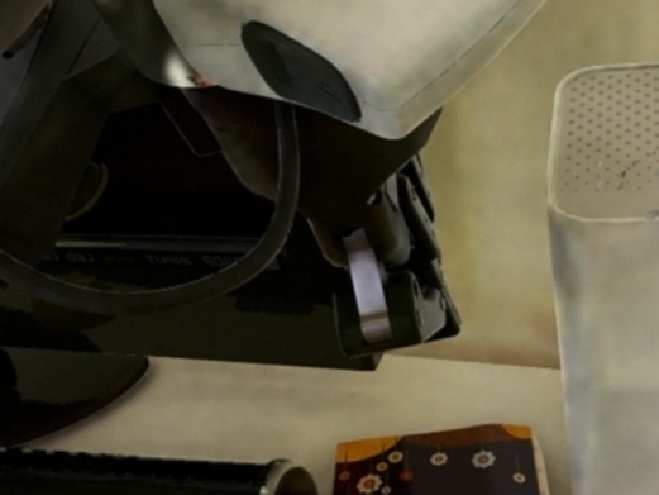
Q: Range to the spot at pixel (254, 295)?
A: ~49.3 centimeters
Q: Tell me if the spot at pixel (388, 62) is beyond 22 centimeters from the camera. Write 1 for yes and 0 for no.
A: 0
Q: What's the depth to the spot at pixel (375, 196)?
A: ~26.4 centimeters
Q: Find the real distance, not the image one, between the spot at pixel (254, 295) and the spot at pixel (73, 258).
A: ~11.6 centimeters
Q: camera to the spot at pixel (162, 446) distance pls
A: ~54.1 centimeters
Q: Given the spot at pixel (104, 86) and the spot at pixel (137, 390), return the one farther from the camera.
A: the spot at pixel (137, 390)
